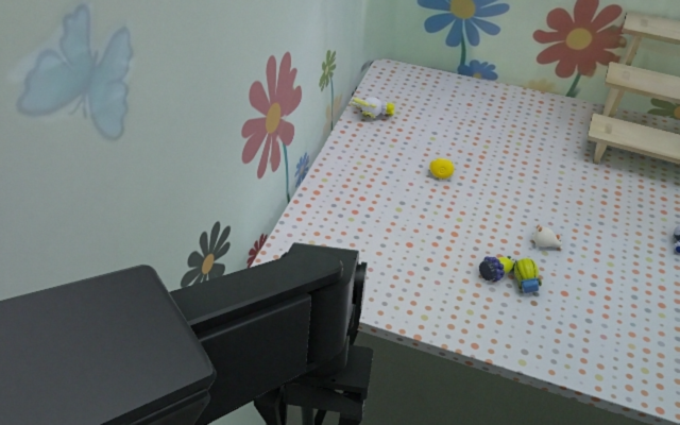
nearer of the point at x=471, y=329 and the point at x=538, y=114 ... the point at x=471, y=329
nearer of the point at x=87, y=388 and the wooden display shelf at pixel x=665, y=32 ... the point at x=87, y=388
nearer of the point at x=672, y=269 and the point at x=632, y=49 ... the point at x=672, y=269
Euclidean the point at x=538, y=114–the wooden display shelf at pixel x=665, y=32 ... 23 centimeters
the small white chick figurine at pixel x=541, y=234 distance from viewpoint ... 79 centimeters
